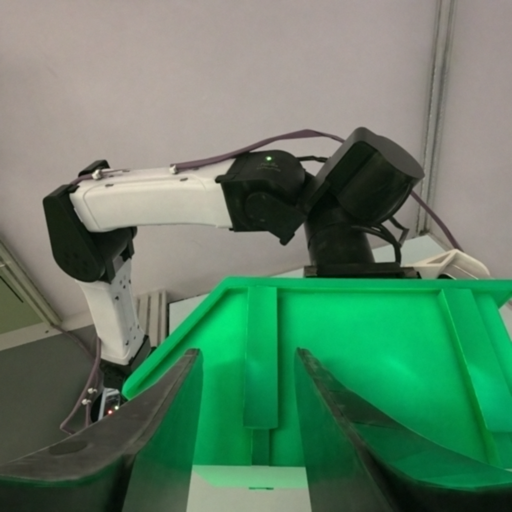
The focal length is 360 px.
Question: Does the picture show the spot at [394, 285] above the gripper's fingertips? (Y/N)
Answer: Y.

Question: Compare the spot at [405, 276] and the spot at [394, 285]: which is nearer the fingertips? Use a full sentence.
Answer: Of the spot at [405, 276] and the spot at [394, 285], the fingers are closer to the spot at [394, 285].

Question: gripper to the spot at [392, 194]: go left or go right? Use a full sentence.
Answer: In the photo, the spot at [392, 194] is found to the right of the gripper.

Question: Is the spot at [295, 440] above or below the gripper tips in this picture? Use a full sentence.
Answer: The spot at [295, 440] appears below the gripper tips in the picture.

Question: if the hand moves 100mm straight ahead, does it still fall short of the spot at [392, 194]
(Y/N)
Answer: Y.

